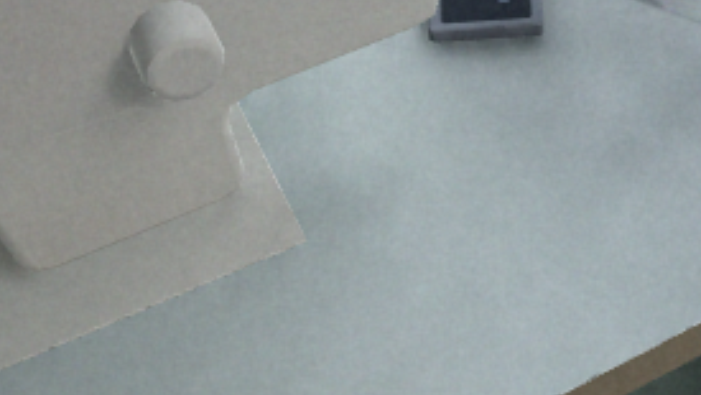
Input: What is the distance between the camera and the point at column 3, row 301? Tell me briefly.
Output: Approximately 61.7 cm.
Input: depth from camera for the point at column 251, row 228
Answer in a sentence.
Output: I'd say 62.6 cm.
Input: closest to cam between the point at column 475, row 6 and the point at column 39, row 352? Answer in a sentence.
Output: The point at column 39, row 352 is closer.
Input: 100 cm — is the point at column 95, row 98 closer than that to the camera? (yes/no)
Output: yes
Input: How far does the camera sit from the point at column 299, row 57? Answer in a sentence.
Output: I'd estimate 58.3 cm.
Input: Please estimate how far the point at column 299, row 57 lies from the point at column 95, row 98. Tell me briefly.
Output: Approximately 10.4 cm.
